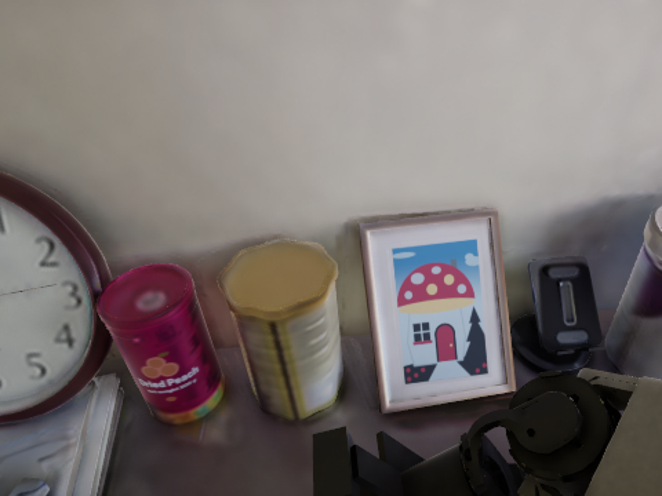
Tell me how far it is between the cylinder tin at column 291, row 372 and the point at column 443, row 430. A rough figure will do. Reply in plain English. I get 7 inches.
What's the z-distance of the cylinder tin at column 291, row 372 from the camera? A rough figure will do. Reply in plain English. 17 inches from the camera.
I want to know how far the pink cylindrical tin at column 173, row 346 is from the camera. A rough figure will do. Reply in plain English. Around 17 inches.
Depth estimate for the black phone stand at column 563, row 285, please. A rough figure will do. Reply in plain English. I'd say 19 inches.
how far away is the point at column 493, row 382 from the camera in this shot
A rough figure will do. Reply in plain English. Depth: 19 inches.
